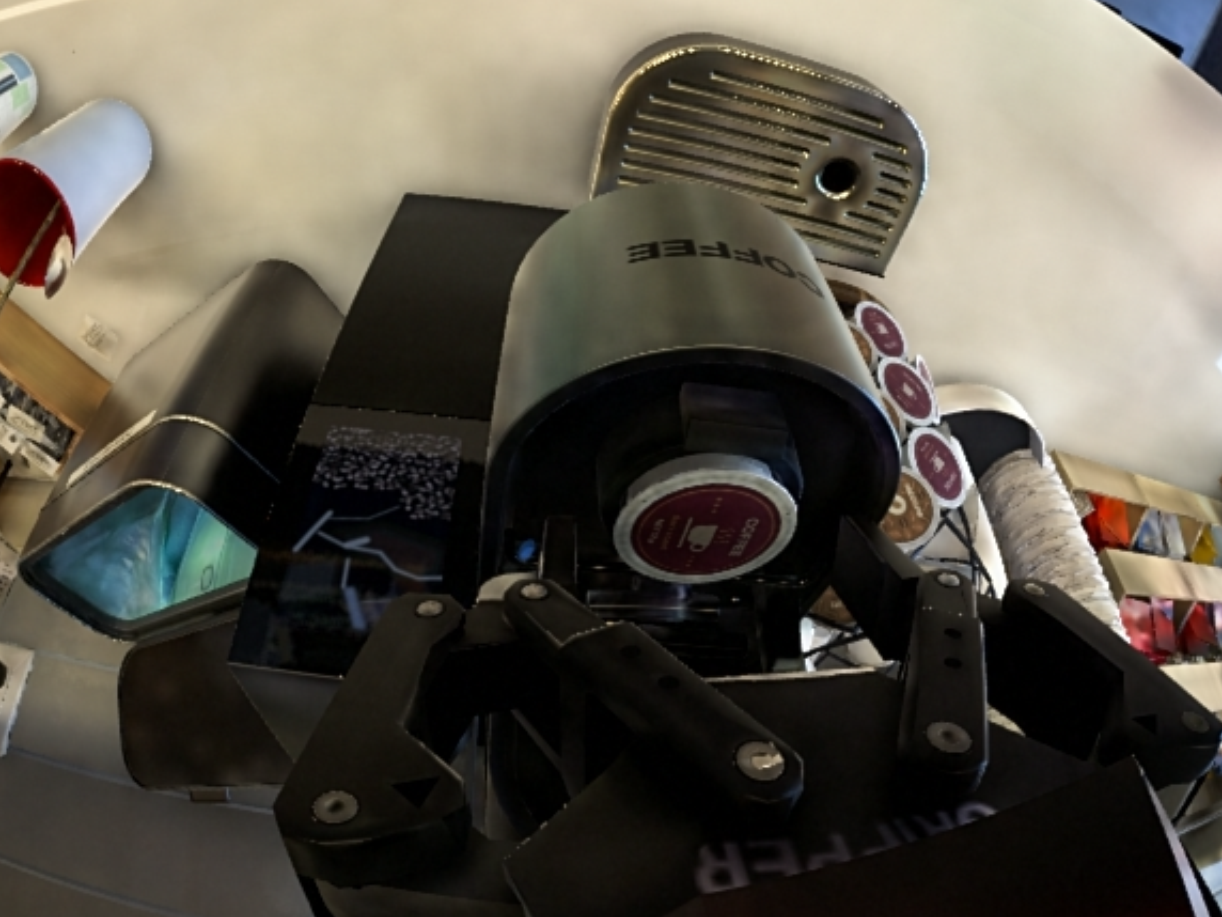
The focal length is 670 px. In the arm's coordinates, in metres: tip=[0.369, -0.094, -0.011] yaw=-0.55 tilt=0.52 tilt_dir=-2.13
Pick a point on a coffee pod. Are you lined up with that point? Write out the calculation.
Coffee pod: pixel (669, 529)
Spot straight below the gripper: (699, 523)
Gap right in the image ≈ -0.008 m
Gap up in the image ≈ -0.002 m
Image right, in the arm's axes = (cos(yaw), sin(yaw)) = (cos(-0.55), sin(-0.55)) = (0.853, -0.523)
Image up, in the arm's axes = (-sin(yaw), cos(yaw)) = (0.523, 0.853)
Move = gap right × image right + gap up × image up = -0.008 × (0.853, -0.523) + (-0.002) × (0.523, 0.853) = (-0.008, 0.002) m
Target = tip + move = (0.369, -0.094) + (-0.008, 0.002) = (0.361, -0.092) m
Length of the move = √((-0.008)² + 0.002²) = 0.008 m
Lined up (within 0.02 m)? 0.008 < 0.02, so yes
